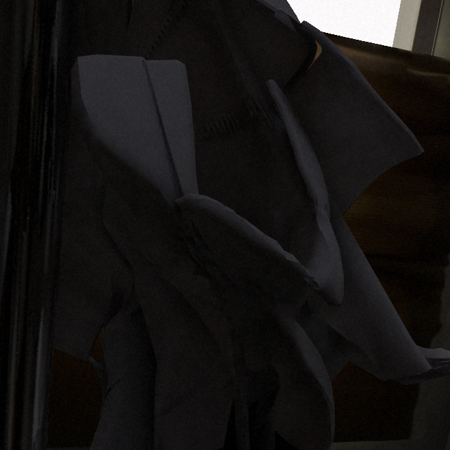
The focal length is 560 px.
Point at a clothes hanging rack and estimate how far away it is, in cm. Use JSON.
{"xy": [37, 118], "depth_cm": 18.8}
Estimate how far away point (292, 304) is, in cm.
9.6
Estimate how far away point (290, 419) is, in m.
0.124
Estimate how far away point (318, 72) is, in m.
0.123
